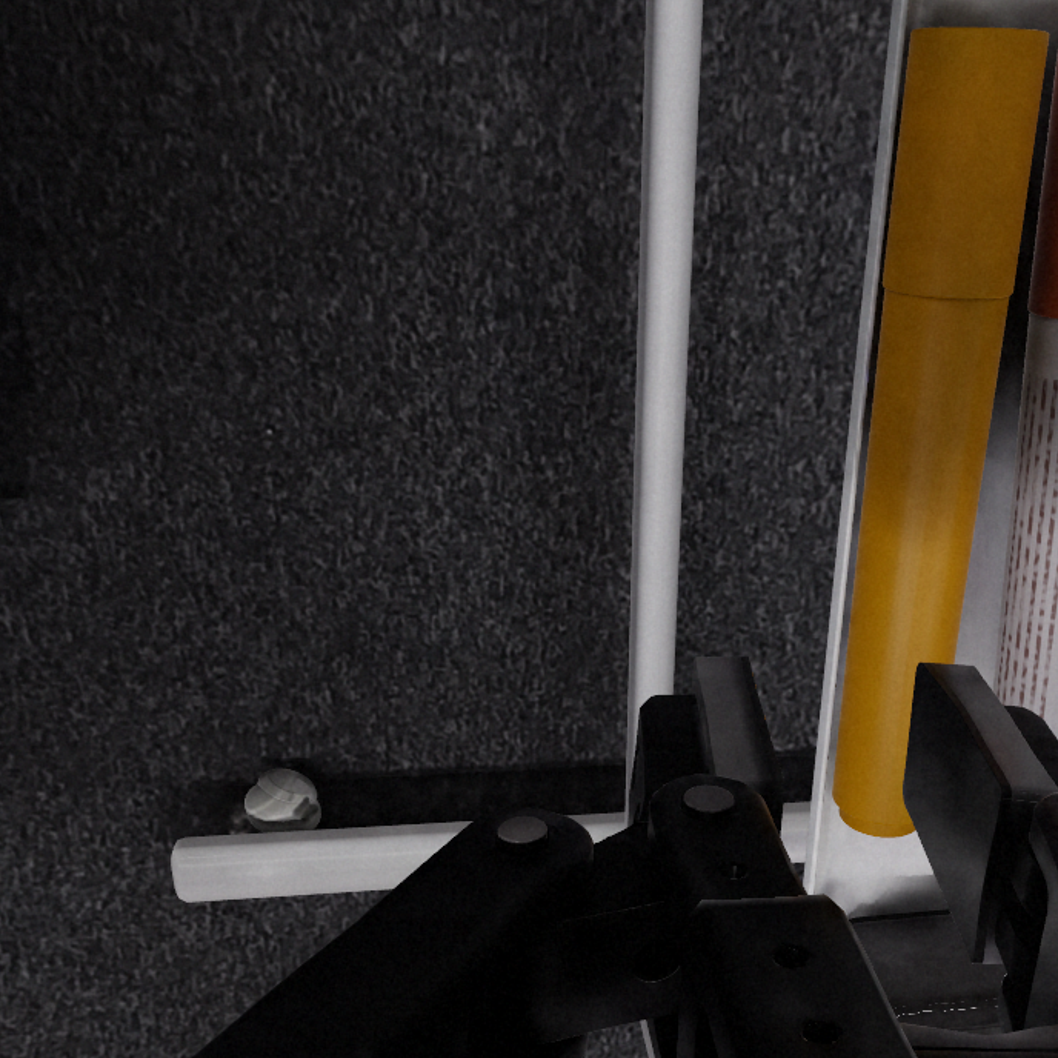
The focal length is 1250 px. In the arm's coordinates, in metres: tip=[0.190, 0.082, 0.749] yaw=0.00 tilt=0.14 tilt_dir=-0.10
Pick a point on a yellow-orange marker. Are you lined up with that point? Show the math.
Yellow-orange marker: pixel (924, 517)
Where the gripper would land: (501, 206)
Error right in the image ≈ 0.031 m
Error up in the image ≈ 0.013 m, ignoring height (the point only appears below the landing spot because of the viewpoint)
Image right, in the arm's axes = (cos(yaw), sin(yaw)) = (cos(0.00), sin(0.00)) = (1.000, 0.000)
Image up, in the arm's axes = (-sin(yaw), cos(yaw)) = (0.000, 1.000)
Move = error right × image right + error up × image up = 0.031 × (1.000, 0.000) + 0.013 × (0.000, 1.000) = (0.031, 0.013) m
Goal = tip + move = (0.190, 0.082) + (0.031, 0.013) = (0.221, 0.095) m
Length of the move = √(0.031² + 0.013²) = 0.034 m
Lined up (within 0.02 m)? 0.034 ≥ 0.02, so no
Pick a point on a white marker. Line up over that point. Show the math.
White marker: pixel (1052, 666)
Where the gripper would land: (501, 206)
Error right in the image ≈ 0.060 m
Error up in the image ≈ -0.017 m
Image right, in the arm's axes = (cos(yaw), sin(yaw)) = (cos(0.00), sin(0.00)) = (1.000, 0.000)
Image up, in the arm's axes = (-sin(yaw), cos(yaw)) = (0.000, 1.000)
Move = error right × image right + error up × image up = 0.060 × (1.000, 0.000) + (-0.017) × (0.000, 1.000) = (0.060, -0.017) m
Goal = tip + move = (0.190, 0.082) + (0.060, -0.017) = (0.250, 0.065) m
Length of the move = √(0.060² + (-0.017)²) = 0.062 m
Lined up already (within 0.02 m)? 0.062 ≥ 0.02, so no
